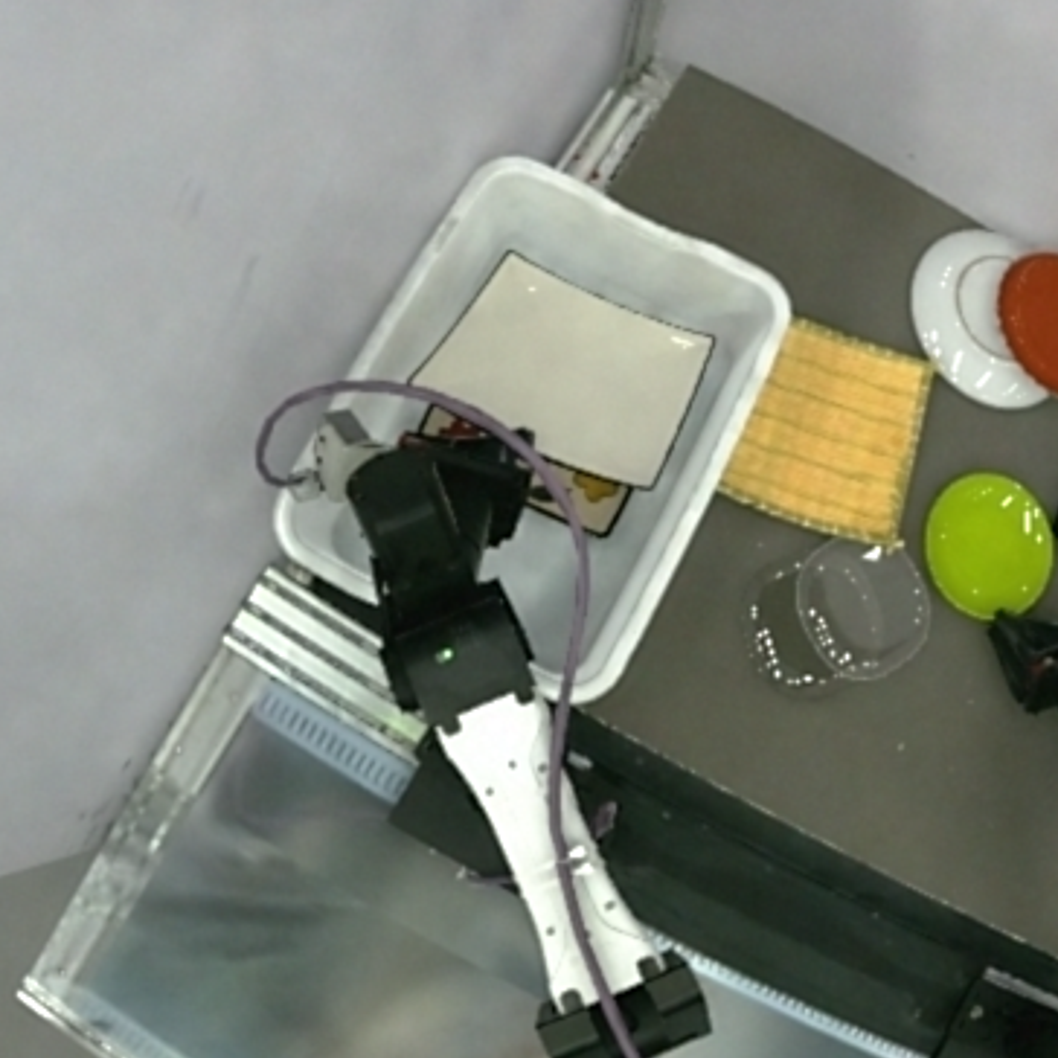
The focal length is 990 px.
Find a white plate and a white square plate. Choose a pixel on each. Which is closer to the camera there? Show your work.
White plate: at (980, 373), depth ≈ 98.4 cm
White square plate: at (614, 414), depth ≈ 82.8 cm
Compare the depths: 82.8 < 98.4
Closer: white square plate
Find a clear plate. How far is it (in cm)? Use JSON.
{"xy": [864, 594], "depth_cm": 91.6}
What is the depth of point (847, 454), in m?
0.972
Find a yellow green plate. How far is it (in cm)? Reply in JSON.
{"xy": [1004, 521], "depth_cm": 95.5}
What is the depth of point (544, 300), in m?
0.906
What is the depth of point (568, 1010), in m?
0.468
